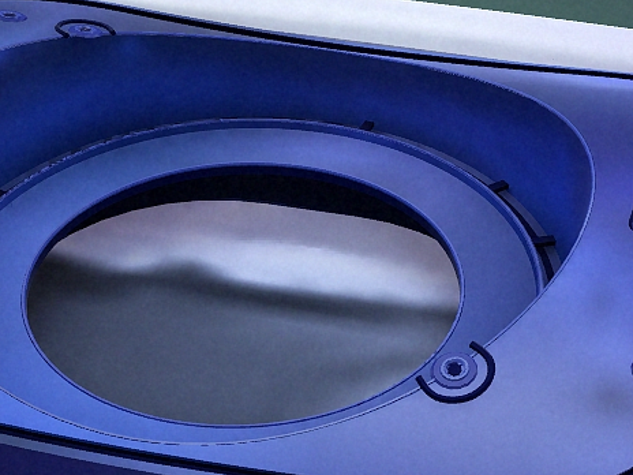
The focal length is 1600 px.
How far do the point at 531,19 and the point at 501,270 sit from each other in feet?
0.36

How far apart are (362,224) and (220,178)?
0.139 feet

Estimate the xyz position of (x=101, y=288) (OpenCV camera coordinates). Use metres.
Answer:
(-0.052, 0.012, 0.385)

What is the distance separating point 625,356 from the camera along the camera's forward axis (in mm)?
286

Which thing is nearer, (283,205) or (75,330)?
(75,330)

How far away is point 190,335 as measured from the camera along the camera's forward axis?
1.218ft

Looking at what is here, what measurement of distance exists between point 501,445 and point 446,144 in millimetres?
131

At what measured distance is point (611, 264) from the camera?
30.3 cm

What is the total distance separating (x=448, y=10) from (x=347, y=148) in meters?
0.07

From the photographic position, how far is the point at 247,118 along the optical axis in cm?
41.1

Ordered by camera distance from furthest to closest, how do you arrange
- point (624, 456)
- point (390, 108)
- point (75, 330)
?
point (390, 108), point (75, 330), point (624, 456)

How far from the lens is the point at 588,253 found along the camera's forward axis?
306 millimetres

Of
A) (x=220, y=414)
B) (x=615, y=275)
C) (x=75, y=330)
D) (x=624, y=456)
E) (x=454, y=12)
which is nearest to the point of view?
(x=624, y=456)

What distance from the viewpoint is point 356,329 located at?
0.37m

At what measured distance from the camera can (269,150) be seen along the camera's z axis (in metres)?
0.40

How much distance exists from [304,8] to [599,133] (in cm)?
12.8

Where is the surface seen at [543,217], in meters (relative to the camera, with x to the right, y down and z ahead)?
(0.053, -0.005, 0.368)

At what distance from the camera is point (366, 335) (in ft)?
1.22

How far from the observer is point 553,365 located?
28.7 centimetres

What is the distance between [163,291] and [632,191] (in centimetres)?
12.1

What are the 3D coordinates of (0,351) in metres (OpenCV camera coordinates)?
(-0.066, 0.024, 0.334)

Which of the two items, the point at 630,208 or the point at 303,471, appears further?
the point at 630,208
